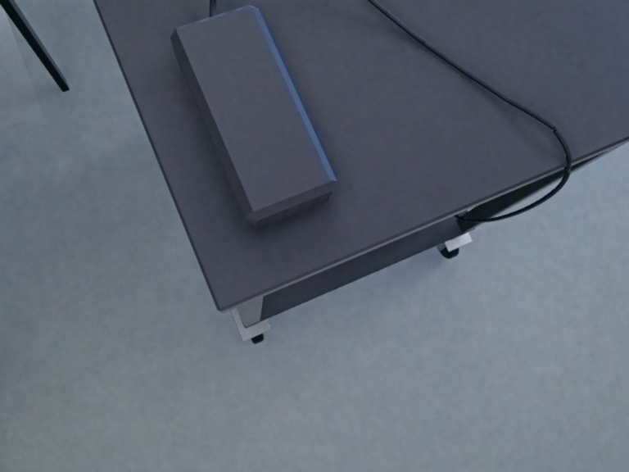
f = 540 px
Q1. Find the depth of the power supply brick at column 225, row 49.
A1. approximately 0.346 m

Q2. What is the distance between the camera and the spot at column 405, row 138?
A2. approximately 0.385 m

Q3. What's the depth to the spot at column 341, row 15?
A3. approximately 0.400 m

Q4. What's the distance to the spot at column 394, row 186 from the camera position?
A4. approximately 0.376 m

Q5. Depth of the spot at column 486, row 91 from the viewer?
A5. approximately 0.400 m

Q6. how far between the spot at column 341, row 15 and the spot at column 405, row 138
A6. approximately 0.105 m

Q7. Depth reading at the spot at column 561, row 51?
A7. approximately 0.414 m

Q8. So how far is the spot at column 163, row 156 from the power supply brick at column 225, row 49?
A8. approximately 0.082 m

